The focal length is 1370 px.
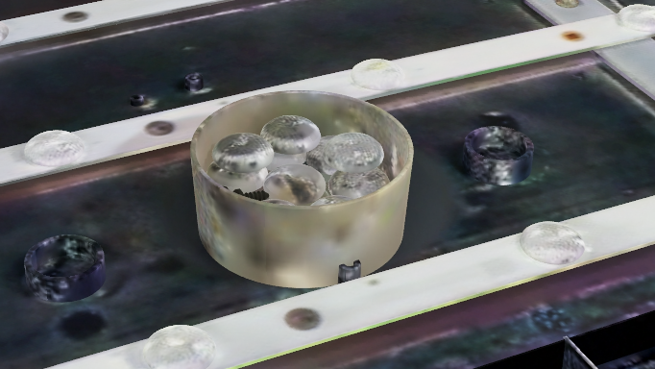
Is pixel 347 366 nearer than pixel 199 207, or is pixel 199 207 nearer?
pixel 347 366

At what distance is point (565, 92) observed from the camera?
0.408m

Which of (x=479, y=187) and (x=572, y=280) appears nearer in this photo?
(x=572, y=280)

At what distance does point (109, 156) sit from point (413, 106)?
91 millimetres

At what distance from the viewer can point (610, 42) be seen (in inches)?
16.71

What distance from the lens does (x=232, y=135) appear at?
34.8 centimetres

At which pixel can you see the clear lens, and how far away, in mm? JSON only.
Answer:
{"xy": [360, 145], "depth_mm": 345}

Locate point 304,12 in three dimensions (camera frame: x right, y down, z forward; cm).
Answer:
(-0.7, -5.6, 44.6)

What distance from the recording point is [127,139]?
14.54 inches

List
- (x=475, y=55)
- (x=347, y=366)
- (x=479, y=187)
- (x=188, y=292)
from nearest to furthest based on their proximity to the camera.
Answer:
(x=347, y=366) → (x=188, y=292) → (x=479, y=187) → (x=475, y=55)

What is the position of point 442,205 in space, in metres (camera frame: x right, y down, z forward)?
(0.030, 0.005, 0.359)

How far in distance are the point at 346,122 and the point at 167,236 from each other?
0.056 m

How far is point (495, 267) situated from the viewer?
32.6 cm

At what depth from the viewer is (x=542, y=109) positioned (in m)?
0.400

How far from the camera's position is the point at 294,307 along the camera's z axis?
311 millimetres

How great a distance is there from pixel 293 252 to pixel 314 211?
13 millimetres

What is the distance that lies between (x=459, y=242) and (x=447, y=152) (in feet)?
0.136

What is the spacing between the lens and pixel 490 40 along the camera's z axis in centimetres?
42.3
